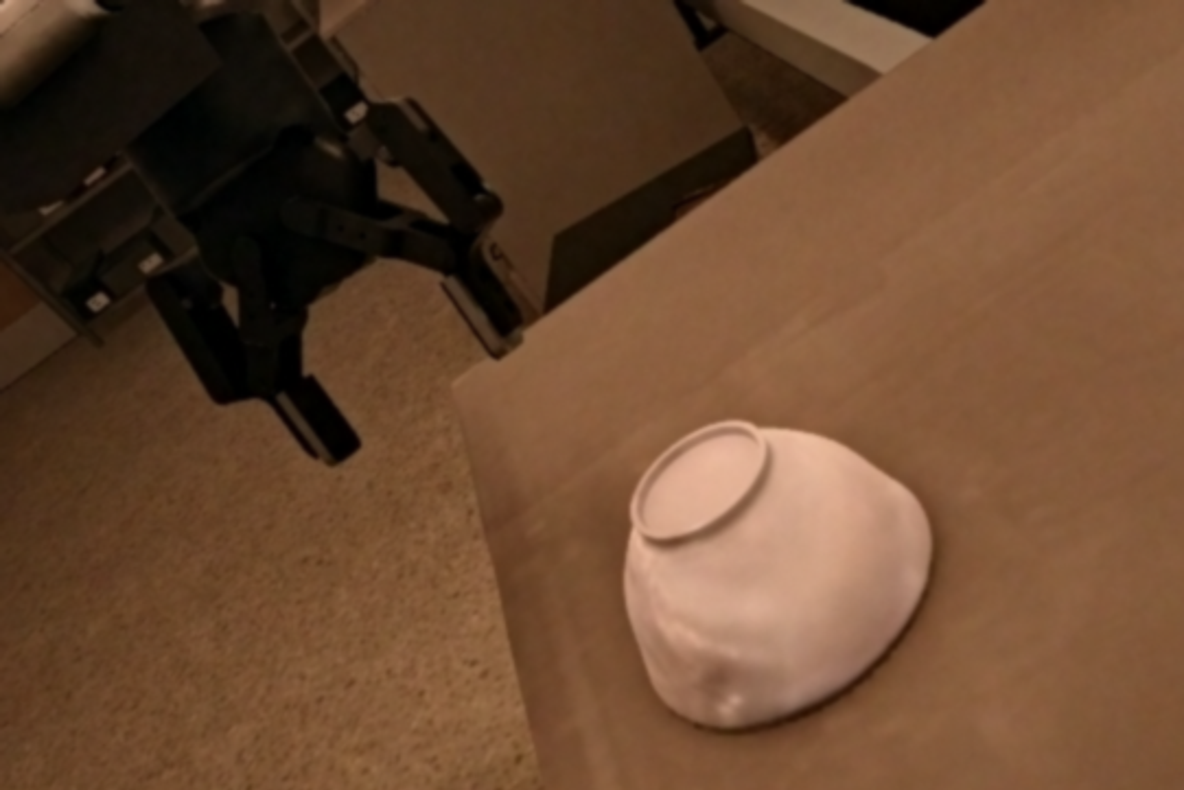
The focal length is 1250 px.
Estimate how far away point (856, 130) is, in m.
0.790
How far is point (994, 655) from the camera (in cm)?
42.8
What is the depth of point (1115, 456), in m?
0.465
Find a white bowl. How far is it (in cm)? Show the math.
Pixel: (769, 554)
Edge pixels: (747, 726), (798, 431)
Apparent span = sqrt((798 - 747)^2 + (726 - 431)^2) = 299 px
True span: about 11.2 cm
Distance = focal length * true span / apparent span = 1250 * 11.2 / 299 = 46.8 cm
